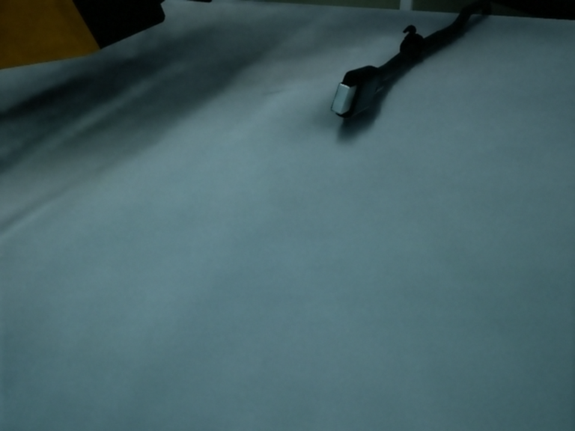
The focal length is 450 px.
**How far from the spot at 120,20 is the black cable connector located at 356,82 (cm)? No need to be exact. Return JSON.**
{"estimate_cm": 7}

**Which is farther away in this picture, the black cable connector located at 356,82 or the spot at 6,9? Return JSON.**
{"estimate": "black cable connector located at 356,82"}

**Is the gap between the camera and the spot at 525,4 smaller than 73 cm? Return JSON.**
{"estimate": true}

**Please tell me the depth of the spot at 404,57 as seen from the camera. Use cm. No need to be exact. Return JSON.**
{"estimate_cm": 19}

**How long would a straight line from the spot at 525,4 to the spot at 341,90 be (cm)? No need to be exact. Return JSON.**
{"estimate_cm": 24}

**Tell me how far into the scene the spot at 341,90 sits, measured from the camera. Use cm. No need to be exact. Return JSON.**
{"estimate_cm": 13}

